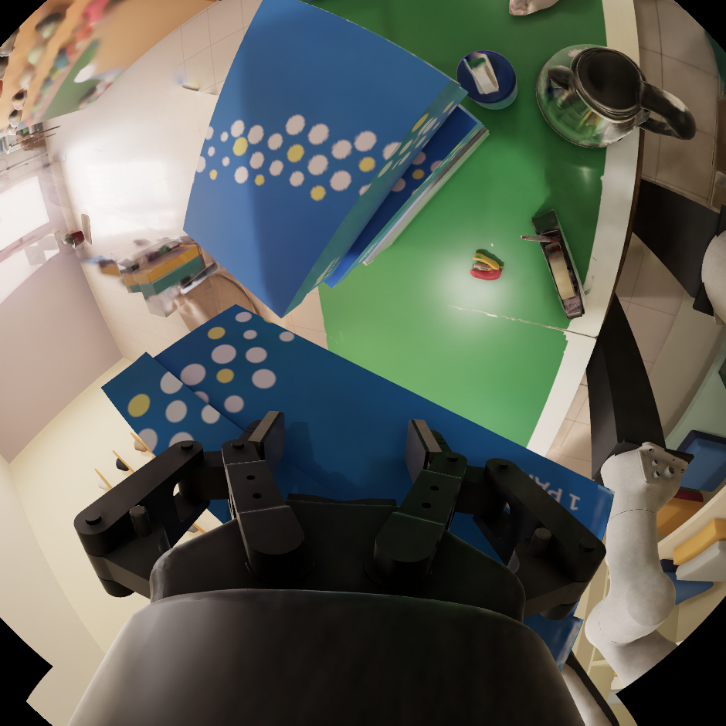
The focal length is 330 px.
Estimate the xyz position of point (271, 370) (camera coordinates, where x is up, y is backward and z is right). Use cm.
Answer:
(-0.5, -20.4, -5.8)

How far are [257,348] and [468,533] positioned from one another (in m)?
0.173

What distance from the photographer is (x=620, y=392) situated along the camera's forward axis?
0.632 metres

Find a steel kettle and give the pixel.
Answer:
(599, 108)

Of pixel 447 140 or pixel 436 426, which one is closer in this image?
pixel 436 426

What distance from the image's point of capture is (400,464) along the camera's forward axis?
0.519ft

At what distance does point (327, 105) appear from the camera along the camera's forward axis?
199 mm

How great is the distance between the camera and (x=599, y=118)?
0.742ft

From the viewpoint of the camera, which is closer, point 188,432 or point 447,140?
point 188,432

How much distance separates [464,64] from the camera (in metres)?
0.296

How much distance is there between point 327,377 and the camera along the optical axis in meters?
0.201

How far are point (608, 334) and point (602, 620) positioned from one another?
2.637 ft

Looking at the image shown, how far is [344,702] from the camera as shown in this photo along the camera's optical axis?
0.62 inches

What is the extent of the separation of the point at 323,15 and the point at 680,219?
0.605 m

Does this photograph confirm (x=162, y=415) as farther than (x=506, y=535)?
Yes

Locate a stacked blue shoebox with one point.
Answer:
(293, 74)

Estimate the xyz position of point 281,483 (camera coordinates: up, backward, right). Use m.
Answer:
(-0.056, -0.142, -0.038)

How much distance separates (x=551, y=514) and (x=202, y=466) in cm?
11.2

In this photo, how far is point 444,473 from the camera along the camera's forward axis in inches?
4.02
